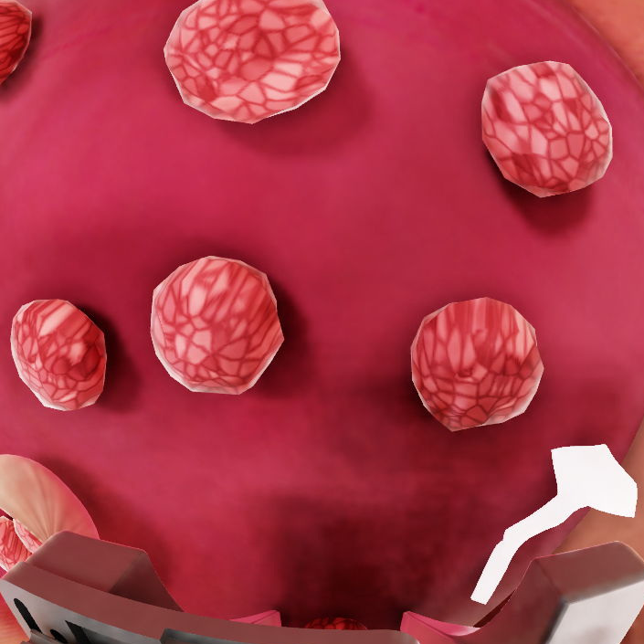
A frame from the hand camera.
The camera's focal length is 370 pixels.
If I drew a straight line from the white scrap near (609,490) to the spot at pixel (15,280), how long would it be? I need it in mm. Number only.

183

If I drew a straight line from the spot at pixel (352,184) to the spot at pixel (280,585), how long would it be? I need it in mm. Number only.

131

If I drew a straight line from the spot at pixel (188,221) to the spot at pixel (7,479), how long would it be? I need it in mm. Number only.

96

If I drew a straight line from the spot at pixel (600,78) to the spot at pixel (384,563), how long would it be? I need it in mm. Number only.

159

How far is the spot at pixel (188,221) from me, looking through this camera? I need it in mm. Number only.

72

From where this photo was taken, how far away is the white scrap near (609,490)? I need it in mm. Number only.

76

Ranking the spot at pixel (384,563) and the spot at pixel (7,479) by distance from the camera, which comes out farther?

spot at pixel (384,563)

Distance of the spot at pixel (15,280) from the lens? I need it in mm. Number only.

81

